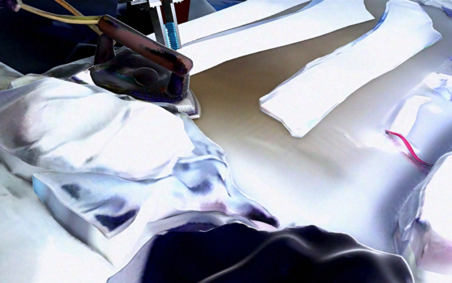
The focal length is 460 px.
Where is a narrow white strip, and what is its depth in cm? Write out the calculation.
Location: (401, 127)
Opposite edges: (401, 108), (415, 118)
Size in pixels = sqrt((415 - 401)^2 + (118 - 108)^2) = 17 px
True size ≈ 3.2 cm
Distance = focal length * true size / size in pixels = 460 * 3.2 / 17 = 86.6 cm
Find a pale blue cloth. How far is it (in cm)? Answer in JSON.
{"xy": [207, 178], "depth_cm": 58.0}
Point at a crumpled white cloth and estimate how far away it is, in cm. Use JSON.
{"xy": [70, 140], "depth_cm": 58.3}
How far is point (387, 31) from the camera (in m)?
1.140
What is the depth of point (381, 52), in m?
1.029
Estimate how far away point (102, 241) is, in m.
0.496
